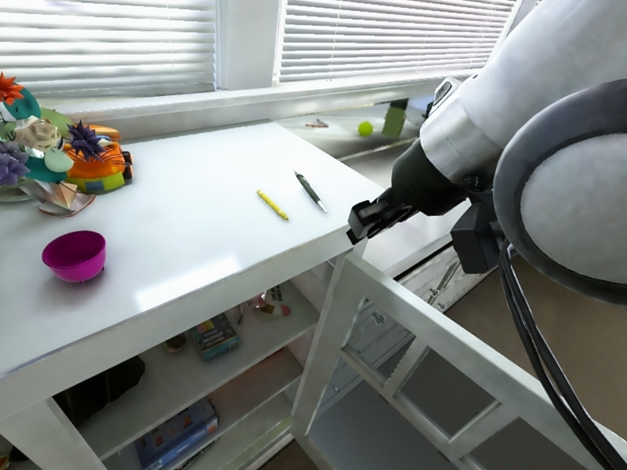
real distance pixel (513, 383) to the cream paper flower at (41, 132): 657mm.
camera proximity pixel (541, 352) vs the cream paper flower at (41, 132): Pixel (541, 352).
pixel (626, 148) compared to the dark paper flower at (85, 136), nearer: Pixel (626, 148).
